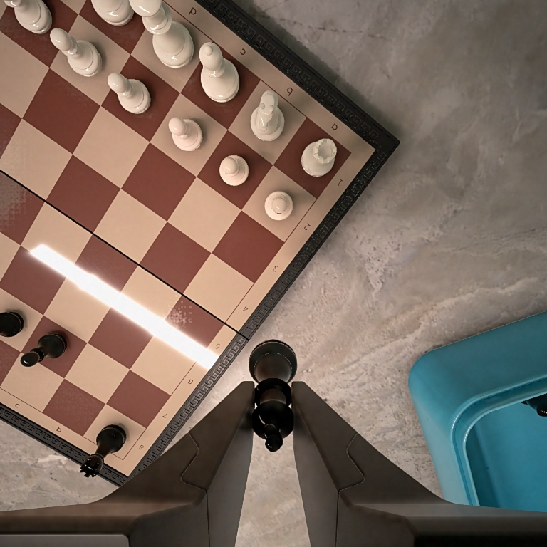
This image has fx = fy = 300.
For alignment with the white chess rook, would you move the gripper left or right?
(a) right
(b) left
(a)

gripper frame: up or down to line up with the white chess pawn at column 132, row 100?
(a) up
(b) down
(a)

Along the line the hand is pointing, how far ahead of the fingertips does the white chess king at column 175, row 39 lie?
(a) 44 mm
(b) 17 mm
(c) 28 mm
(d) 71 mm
(d)

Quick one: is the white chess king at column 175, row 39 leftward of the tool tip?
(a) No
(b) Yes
(b)

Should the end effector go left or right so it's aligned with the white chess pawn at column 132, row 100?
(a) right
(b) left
(b)

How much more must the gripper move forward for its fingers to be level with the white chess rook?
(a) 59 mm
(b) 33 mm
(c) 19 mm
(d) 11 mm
(a)

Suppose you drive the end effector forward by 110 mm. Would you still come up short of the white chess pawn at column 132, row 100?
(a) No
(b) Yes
(a)

